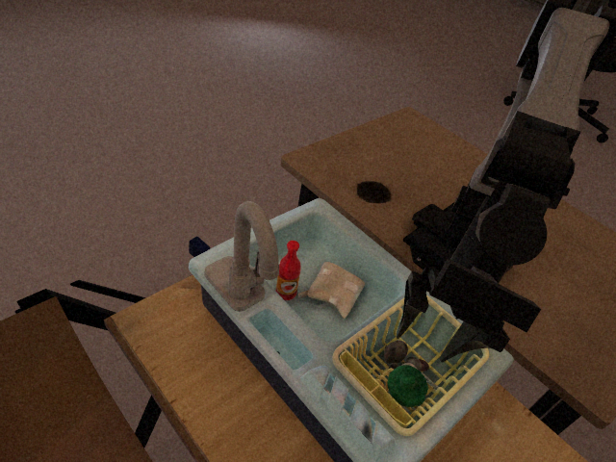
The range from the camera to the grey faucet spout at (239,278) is 597 millimetres.
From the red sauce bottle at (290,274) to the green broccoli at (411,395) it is 230 millimetres.
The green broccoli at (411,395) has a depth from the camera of 556 millimetres.
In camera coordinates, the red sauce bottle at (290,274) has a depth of 675 millimetres.
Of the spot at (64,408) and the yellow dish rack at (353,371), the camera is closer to the spot at (64,408).
